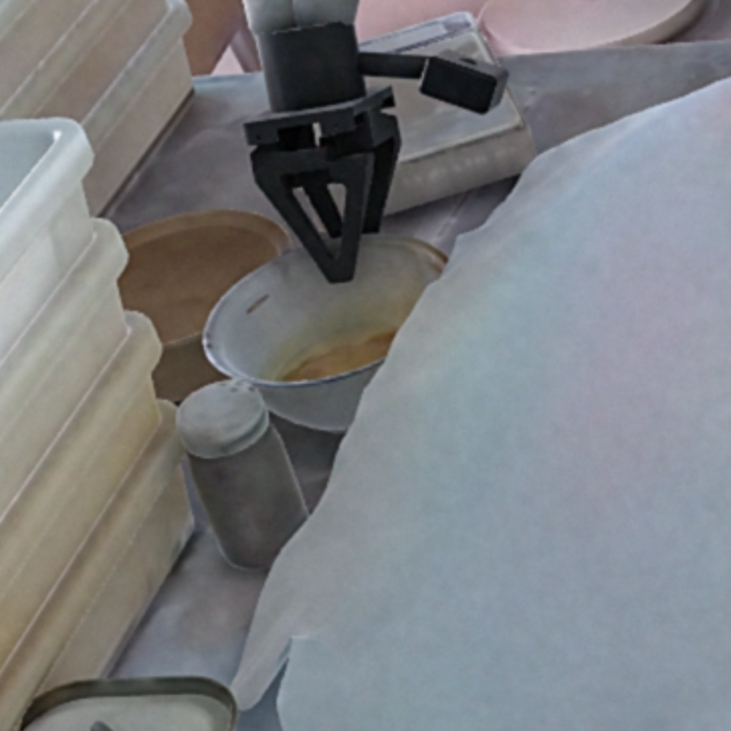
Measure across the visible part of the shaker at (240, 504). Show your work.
True size ≈ 5.0 cm
Endpoints: (208, 517), (296, 482)
Size in the image = √((296 − 208)² + (517 − 482)²) = 95 px
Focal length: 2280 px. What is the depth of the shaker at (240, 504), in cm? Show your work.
Distance = focal length × true size ÷ size in the image = 2280 × 5.0 ÷ 95 = 120.0 cm
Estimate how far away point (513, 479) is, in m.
1.086
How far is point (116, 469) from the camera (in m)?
1.170
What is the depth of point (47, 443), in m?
1.112
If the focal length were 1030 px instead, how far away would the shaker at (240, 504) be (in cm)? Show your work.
Distance = focal length × true size ÷ size in the image = 1030 × 5.0 ÷ 95 = 54.2 cm
